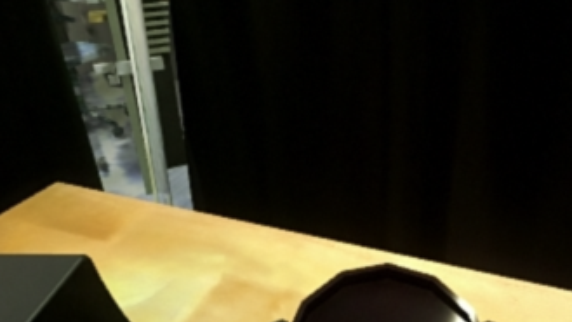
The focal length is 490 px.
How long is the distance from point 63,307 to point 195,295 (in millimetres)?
385

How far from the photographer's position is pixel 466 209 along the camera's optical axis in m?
0.67

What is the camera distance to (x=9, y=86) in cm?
63.5

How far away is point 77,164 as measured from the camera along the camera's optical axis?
0.77 m

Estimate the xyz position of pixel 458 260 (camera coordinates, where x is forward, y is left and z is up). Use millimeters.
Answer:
(716, -262, -144)

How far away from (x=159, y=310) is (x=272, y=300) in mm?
87

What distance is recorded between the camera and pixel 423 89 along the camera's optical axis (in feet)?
2.04

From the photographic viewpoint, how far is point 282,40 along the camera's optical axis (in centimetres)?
68.7

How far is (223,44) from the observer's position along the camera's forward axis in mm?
710

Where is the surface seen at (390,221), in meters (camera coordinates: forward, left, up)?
(0.755, -0.169, -0.090)

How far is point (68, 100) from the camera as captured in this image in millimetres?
741

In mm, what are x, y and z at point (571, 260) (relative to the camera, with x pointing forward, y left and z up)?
(603, -374, -127)

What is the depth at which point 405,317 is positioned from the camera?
154 millimetres

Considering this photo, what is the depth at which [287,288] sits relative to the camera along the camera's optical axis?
42.1 cm
